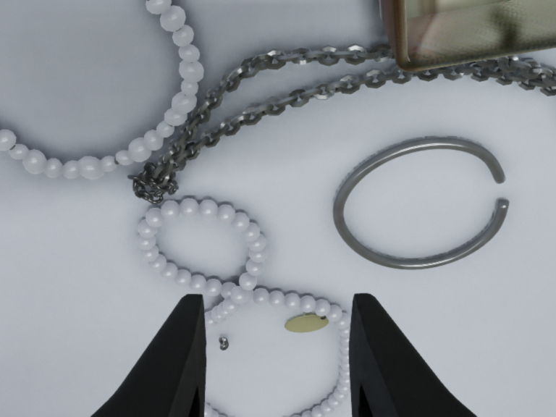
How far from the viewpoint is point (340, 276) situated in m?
0.31

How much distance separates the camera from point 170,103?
24.6cm

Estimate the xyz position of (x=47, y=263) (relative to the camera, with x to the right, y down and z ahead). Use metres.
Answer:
(-0.087, 0.021, 0.298)

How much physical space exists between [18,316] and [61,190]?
7.7 cm

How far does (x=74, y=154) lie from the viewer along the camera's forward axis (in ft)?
0.85

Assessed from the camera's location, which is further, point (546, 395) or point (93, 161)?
point (546, 395)

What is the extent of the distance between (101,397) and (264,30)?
21.3 centimetres

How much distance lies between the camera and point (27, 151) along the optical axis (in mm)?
251

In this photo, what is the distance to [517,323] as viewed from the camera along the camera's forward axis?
1.132 feet

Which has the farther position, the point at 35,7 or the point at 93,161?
the point at 93,161

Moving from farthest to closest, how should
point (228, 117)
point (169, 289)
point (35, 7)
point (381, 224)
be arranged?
point (169, 289) > point (381, 224) > point (228, 117) > point (35, 7)

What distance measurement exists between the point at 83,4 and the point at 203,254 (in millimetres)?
112

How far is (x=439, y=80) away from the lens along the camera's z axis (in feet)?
0.81

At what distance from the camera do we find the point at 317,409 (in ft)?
1.25

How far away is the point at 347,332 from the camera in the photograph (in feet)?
1.08

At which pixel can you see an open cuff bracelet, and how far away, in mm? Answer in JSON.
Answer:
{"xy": [342, 198], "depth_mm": 275}

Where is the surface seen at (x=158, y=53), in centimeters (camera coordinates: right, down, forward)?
(-3.5, -4.6, 23.3)

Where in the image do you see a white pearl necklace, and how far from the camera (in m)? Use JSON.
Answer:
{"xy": [245, 287], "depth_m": 0.298}

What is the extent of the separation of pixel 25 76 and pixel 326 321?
0.16m
